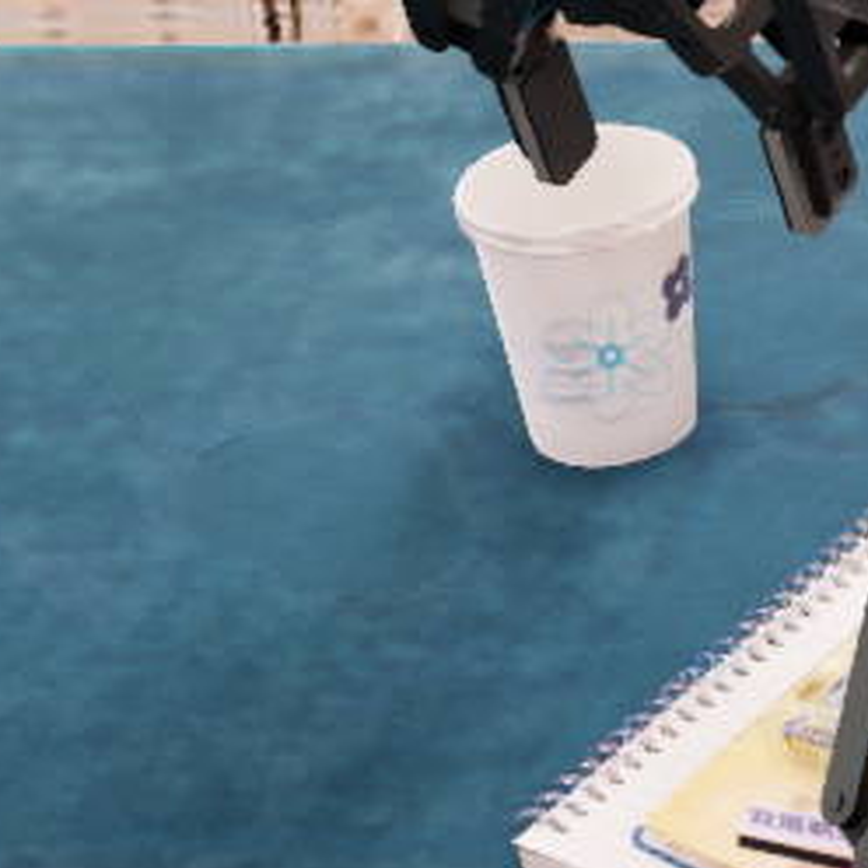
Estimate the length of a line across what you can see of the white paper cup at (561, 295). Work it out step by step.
Real size ~ 6.1 cm
Edges: (490, 295), (692, 295)
Size in pixels = 692 - 490 = 202 px
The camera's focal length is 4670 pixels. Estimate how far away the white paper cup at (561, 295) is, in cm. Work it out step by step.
Depth = focal length * real size / size in pixels = 4670 * 6.1 / 202 = 141.0 cm
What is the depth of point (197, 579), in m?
1.393
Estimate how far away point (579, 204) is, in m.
1.436
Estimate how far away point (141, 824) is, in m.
1.285
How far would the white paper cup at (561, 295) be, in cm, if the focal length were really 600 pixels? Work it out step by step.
Depth = focal length * real size / size in pixels = 600 * 6.1 / 202 = 18.1 cm
